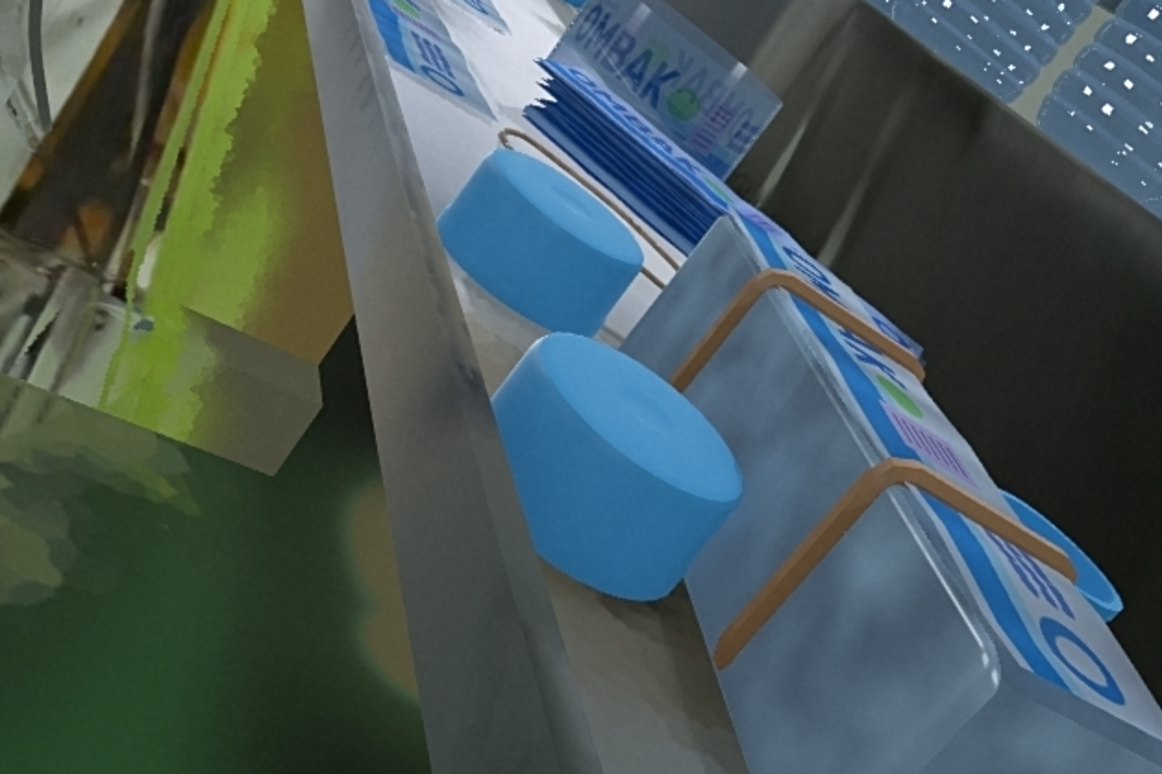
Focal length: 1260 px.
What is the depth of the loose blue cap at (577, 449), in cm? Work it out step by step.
True span ≈ 3.1 cm
Opposite edges: (499, 388), (702, 546)
Apparent span = √((702 - 499)² + (546 - 388)²) = 257 px
Distance = focal length · true span / apparent span = 1260 · 3.1 / 257 = 15.2 cm
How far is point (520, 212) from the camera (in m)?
0.200
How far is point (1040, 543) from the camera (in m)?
0.150
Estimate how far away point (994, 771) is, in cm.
12.1
